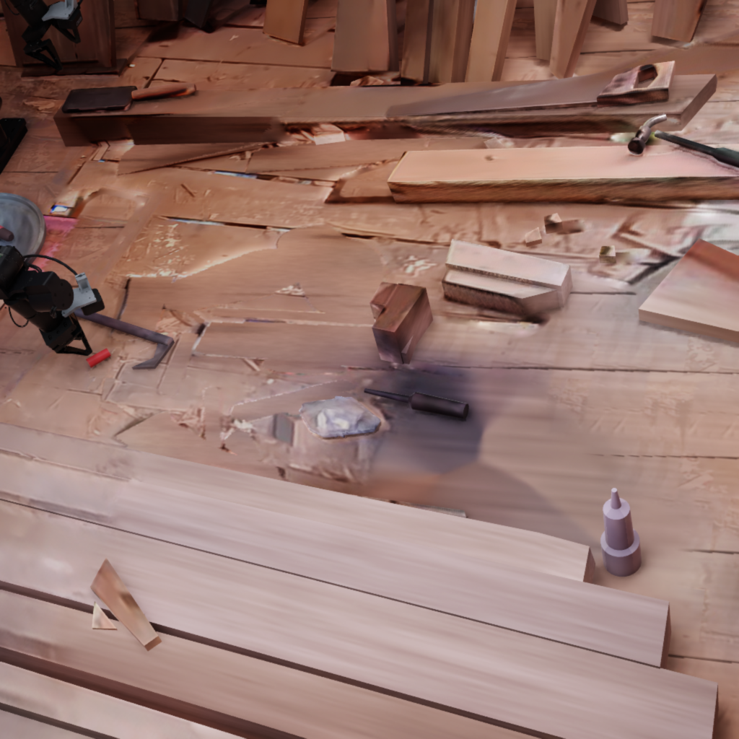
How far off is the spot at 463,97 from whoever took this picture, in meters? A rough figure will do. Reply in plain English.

Estimated at 2.9 m.

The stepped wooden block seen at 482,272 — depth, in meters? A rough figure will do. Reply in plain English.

Roughly 2.5 m from the viewpoint.

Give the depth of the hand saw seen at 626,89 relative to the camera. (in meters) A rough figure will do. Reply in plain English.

Looks like 2.8 m.

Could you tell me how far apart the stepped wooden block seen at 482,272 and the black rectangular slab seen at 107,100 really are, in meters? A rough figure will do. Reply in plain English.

It comes to 1.1 m.

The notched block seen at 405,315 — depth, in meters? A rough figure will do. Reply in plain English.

About 2.4 m from the camera.

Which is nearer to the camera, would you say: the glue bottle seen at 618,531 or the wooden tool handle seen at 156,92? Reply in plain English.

Closer: the glue bottle

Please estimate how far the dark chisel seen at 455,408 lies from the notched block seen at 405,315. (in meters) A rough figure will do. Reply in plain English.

They're about 0.2 m apart.

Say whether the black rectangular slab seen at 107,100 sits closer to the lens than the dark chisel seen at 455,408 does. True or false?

False

